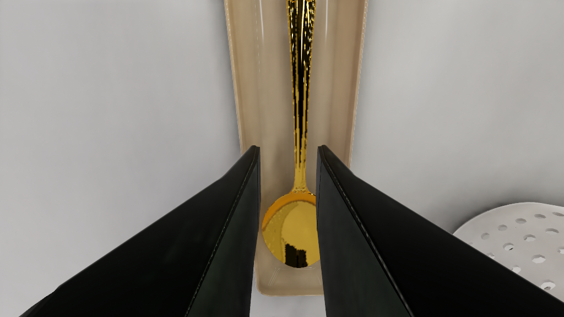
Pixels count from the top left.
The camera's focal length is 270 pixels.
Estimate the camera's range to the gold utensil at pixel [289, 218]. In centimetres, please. 16.0
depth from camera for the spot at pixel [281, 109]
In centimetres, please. 12.9
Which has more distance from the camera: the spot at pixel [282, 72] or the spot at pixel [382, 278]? spot at pixel [282, 72]
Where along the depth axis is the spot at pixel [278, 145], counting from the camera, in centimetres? 13.8
